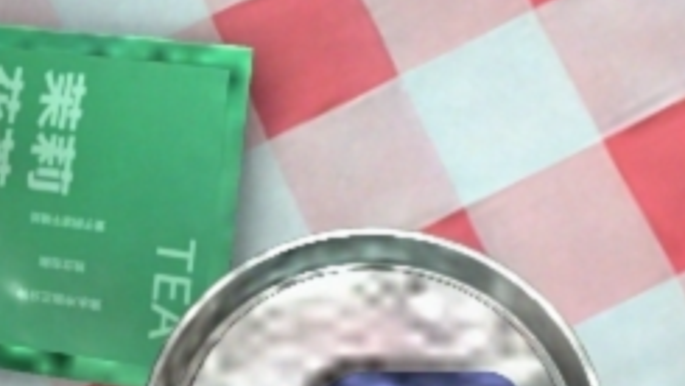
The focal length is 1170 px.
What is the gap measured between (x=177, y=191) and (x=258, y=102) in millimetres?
34

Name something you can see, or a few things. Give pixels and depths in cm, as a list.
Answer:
- green flat packet [99, 191]: 31.7 cm

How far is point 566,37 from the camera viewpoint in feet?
1.043

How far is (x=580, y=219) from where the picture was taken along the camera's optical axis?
30.9 cm

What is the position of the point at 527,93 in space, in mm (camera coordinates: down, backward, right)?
(-27, -316, 50)

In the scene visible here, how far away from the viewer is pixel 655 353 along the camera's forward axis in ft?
0.982

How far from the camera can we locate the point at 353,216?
31.5 centimetres

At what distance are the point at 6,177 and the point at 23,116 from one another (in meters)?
0.018

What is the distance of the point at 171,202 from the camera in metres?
0.315

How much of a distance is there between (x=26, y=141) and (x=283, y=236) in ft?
0.250

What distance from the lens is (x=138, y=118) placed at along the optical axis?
1.046ft

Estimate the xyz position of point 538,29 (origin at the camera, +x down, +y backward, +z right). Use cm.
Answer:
(-4.5, -31.9, 5.4)

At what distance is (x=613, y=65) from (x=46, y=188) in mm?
158

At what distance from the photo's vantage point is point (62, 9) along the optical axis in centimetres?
33.8

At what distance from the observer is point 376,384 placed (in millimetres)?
138
